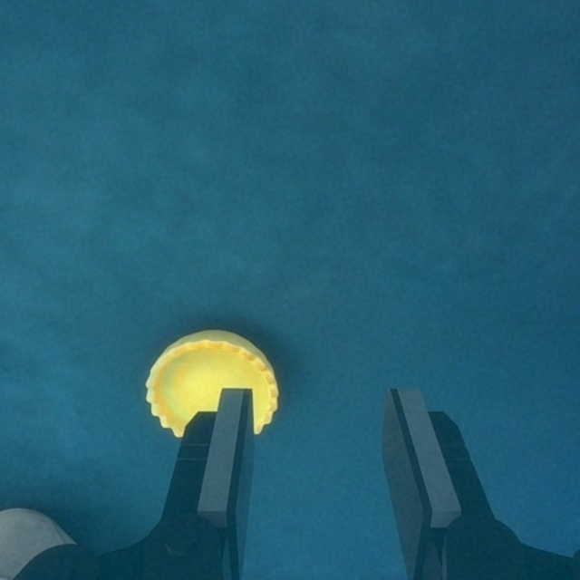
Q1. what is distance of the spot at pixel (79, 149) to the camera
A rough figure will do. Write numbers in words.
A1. Nineteen centimetres

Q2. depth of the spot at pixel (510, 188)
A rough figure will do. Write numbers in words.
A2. Nineteen centimetres

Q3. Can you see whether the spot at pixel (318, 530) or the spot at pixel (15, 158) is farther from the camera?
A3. The spot at pixel (318, 530)

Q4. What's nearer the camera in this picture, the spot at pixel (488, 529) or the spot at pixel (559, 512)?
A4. The spot at pixel (488, 529)

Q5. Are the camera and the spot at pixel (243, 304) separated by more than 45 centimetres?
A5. No

